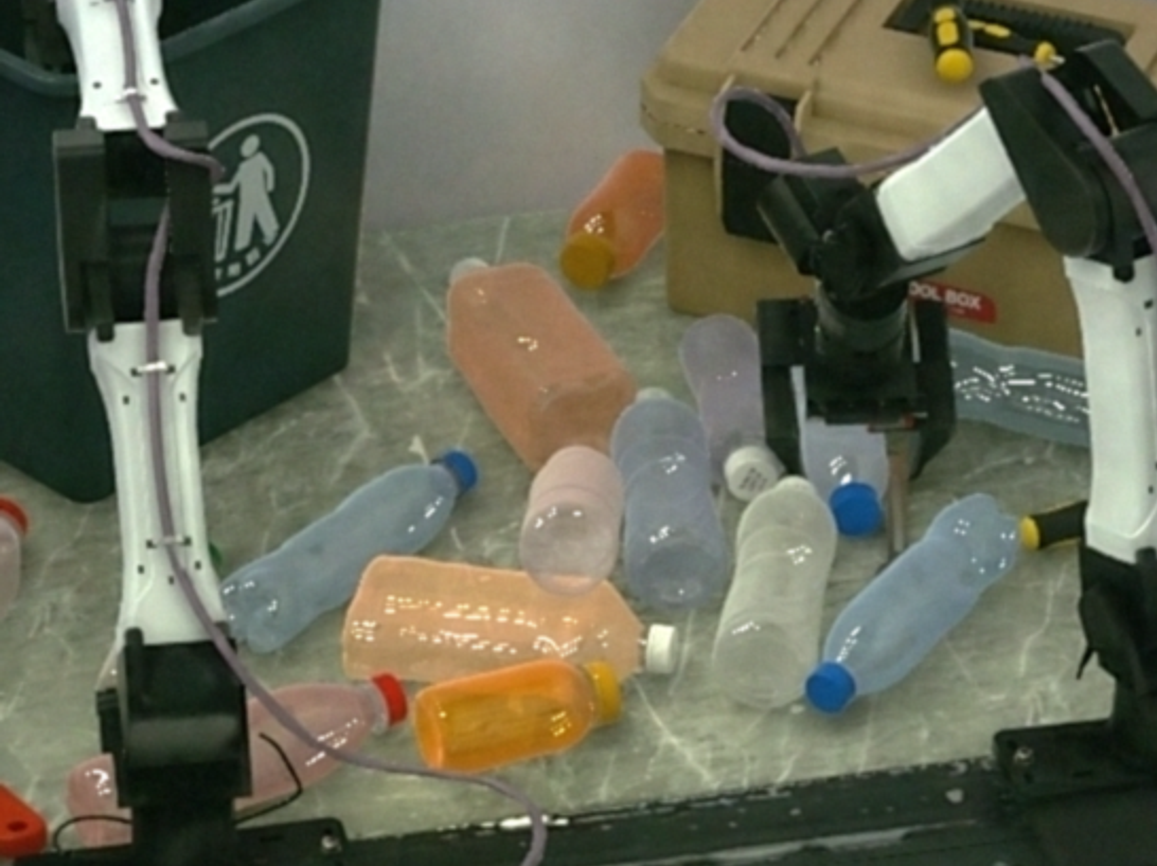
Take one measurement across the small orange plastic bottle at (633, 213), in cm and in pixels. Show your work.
Real span ≈ 5.9 cm
Opposite edges: (597, 184), (660, 236)
Span in the image = √((660 - 597)² + (236 - 184)²) = 82 px
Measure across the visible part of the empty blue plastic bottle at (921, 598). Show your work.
Real span ≈ 5.6 cm
Opposite edges: (890, 567), (951, 628)
Span in the image = √((951 - 890)² + (628 - 567)²) = 86 px
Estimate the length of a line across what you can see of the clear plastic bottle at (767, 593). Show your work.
Real span ≈ 5.9 cm
Opposite edges: (731, 586), (822, 605)
Span in the image = √((822 - 731)² + (605 - 586)²) = 93 px
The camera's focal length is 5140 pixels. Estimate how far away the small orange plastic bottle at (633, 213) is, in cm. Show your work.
Distance = focal length × real span / span in the image = 5140 × 5.9 / 82 = 369.8 cm
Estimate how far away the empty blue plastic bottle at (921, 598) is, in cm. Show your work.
Distance = focal length × real span / span in the image = 5140 × 5.6 / 86 = 334.7 cm
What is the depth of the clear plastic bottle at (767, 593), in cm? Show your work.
Distance = focal length × real span / span in the image = 5140 × 5.9 / 93 = 326.1 cm
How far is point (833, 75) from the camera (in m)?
3.51
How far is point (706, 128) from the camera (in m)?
3.52
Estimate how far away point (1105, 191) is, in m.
3.01
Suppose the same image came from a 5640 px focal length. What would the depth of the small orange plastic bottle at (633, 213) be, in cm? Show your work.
Distance = focal length × real span / span in the image = 5640 × 5.9 / 82 = 405.8 cm
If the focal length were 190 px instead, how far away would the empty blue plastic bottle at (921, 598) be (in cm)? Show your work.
Distance = focal length × real span / span in the image = 190 × 5.6 / 86 = 12.4 cm
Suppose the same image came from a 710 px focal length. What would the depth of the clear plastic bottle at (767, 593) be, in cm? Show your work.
Distance = focal length × real span / span in the image = 710 × 5.9 / 93 = 45.0 cm
